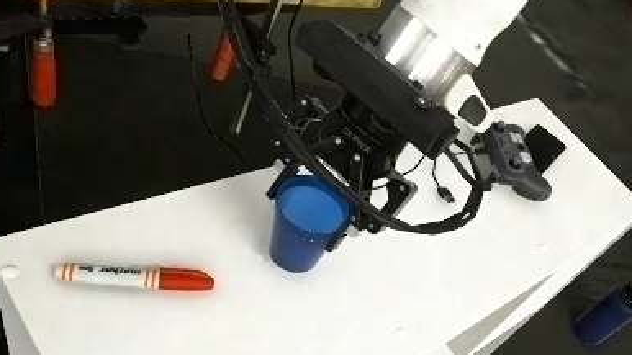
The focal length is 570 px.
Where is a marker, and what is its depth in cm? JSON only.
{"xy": [95, 274], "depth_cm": 51.7}
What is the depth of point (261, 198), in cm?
66.8
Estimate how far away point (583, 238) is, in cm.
87.9
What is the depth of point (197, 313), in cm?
54.9
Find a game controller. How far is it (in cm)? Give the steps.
Pixel: (511, 136)
Edges: (488, 175), (530, 155)
Apparent size = √((530 - 488)² + (175 - 155)²) = 47 px
Actual size ≈ 7.3 cm
Distance = focal length × actual size / apparent size = 570 × 7.3 / 47 = 88.5 cm
